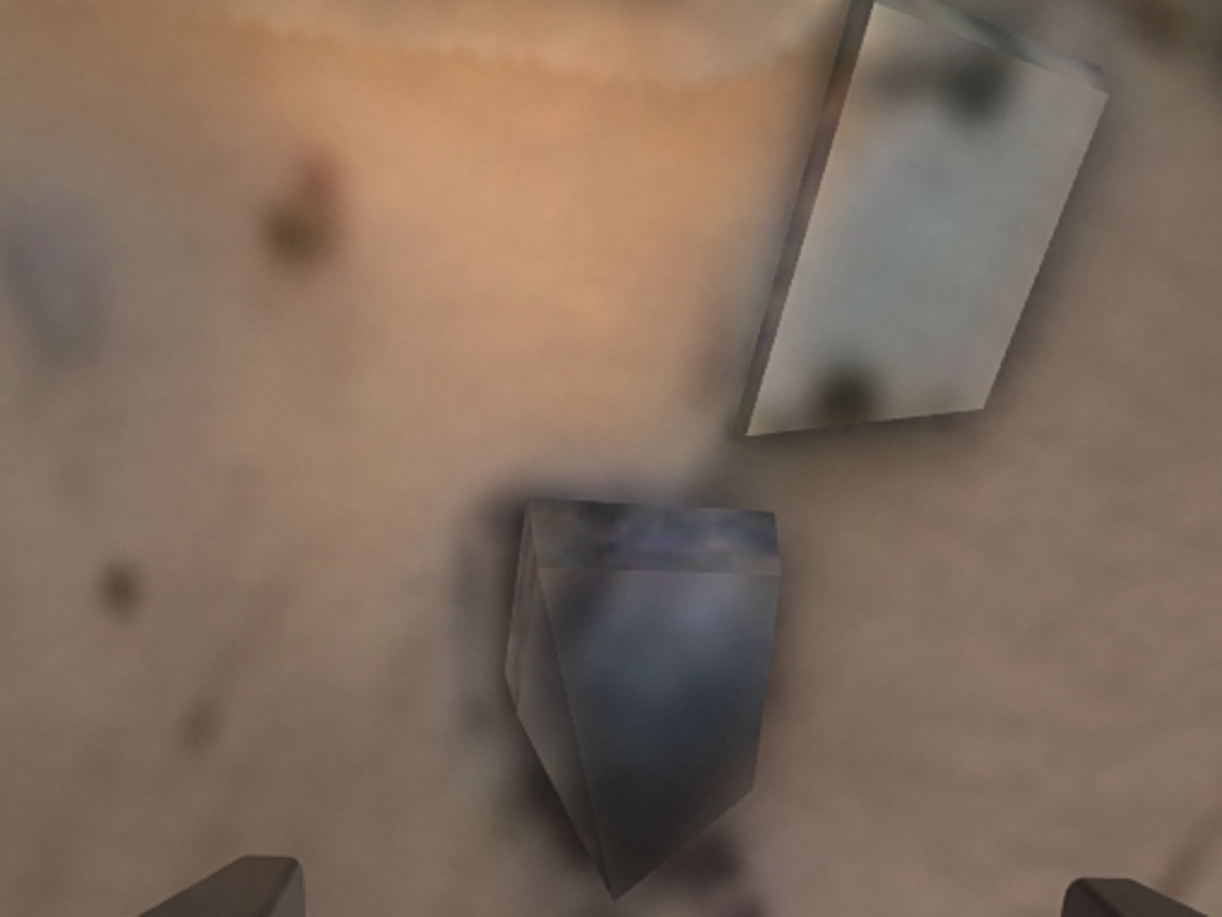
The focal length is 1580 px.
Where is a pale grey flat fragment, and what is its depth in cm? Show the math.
Position in the image: (905, 162)
Edges: (876, 421), (986, 22)
Size in the image = sqrt((986 - 876)^2 + (421 - 22)^2) = 414 px
Real size: about 3.8 cm
Depth = focal length * real size / size in the image = 1580 * 3.8 / 414 = 14.5 cm
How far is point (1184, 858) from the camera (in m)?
0.175
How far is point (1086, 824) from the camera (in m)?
0.174
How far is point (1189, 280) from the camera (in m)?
0.158
